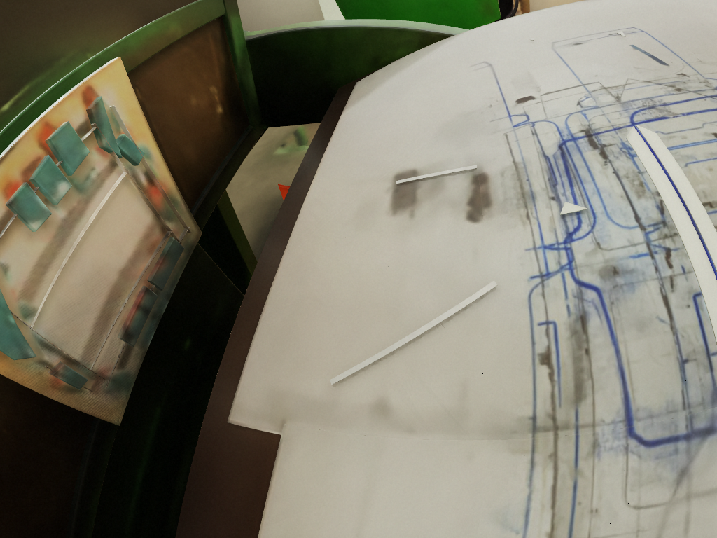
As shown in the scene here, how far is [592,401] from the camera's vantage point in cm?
8.9

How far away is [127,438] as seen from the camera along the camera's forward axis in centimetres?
36.7

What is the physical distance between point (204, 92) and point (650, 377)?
0.48 meters

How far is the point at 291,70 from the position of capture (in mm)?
428

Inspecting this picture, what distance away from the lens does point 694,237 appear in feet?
0.29

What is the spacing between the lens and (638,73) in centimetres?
14.8

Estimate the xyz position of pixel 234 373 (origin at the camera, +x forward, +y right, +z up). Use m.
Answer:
(0.199, -0.080, -0.067)

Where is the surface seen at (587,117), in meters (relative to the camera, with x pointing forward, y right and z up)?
(0.156, 0.139, 0.092)

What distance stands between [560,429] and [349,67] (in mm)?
476

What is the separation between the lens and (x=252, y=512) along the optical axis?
0.433 ft

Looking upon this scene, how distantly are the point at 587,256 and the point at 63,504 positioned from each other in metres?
0.43

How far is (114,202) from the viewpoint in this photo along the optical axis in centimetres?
23.1

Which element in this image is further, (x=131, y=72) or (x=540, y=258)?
(x=131, y=72)

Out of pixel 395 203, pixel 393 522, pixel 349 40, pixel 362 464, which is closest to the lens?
pixel 393 522

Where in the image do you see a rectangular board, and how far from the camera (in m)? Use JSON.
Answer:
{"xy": [80, 171], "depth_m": 0.186}

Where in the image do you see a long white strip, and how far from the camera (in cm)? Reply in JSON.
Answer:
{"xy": [435, 322], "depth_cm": 14.2}

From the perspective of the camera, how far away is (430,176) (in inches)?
7.86

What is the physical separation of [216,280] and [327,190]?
42.3 centimetres

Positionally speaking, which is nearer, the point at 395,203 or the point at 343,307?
the point at 343,307
